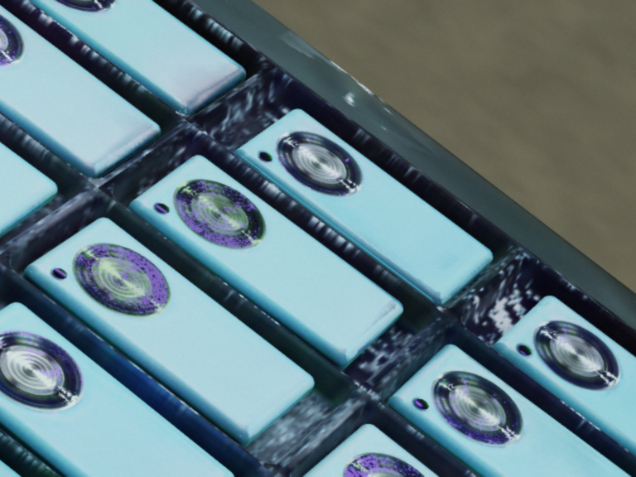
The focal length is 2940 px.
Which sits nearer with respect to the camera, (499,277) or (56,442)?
(56,442)

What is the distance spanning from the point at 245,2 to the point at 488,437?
0.903ft

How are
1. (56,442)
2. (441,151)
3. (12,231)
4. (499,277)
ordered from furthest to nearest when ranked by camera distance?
1. (441,151)
2. (499,277)
3. (12,231)
4. (56,442)

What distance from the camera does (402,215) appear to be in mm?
1207

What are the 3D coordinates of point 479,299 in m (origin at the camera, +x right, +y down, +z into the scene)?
(0.065, 0.024, 1.183)

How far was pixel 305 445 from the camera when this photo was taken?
1069mm

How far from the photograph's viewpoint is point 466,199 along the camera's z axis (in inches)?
49.69

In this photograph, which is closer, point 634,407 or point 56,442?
point 56,442

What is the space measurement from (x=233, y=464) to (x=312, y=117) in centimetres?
23.3

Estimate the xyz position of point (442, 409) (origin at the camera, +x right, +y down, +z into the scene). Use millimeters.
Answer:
(48, 65, 1122)

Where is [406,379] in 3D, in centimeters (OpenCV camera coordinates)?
(3.4, 5.4, 113.5)

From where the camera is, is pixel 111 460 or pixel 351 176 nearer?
pixel 111 460

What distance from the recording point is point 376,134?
1.27 metres

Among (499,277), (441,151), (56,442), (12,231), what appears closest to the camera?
(56,442)

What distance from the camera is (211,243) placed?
113.9 centimetres

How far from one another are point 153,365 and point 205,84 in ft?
0.60

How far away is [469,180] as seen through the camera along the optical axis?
127.4 centimetres

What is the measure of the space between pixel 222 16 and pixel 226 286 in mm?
206

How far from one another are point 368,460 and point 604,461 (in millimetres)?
110

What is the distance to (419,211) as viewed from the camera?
1.22 meters

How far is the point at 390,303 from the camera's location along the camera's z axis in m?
1.16

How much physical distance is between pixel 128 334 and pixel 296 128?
17.6 cm

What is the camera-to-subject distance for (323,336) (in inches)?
44.29
